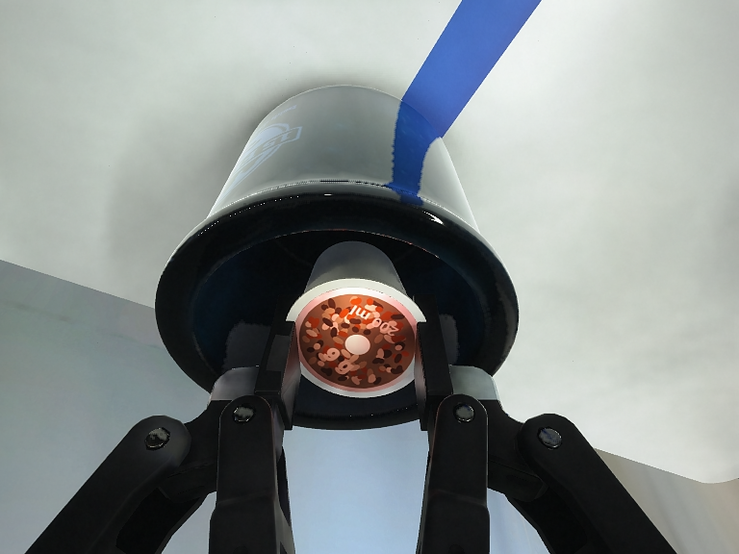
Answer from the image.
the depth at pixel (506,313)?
110 millimetres

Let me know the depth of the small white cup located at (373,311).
118 millimetres

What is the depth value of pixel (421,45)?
148 millimetres

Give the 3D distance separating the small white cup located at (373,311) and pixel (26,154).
172 millimetres

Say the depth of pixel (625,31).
146 millimetres

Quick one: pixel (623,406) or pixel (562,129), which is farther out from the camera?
pixel (623,406)

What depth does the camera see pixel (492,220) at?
201 millimetres

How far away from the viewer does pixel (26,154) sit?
174 millimetres

